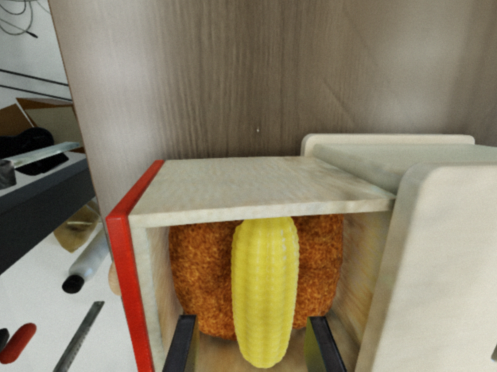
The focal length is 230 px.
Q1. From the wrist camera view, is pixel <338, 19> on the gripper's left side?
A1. no

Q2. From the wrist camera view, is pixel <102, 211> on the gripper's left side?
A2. yes

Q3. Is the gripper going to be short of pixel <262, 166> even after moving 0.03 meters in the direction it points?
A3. yes

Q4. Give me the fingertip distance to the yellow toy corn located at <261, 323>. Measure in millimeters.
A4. Looks like 12 millimeters.

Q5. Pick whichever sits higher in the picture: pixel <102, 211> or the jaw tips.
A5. Pixel <102, 211> is higher in the picture.

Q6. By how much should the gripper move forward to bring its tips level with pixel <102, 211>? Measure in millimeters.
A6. Roughly 84 millimeters.

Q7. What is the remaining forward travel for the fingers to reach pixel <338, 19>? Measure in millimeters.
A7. 111 millimeters ahead.

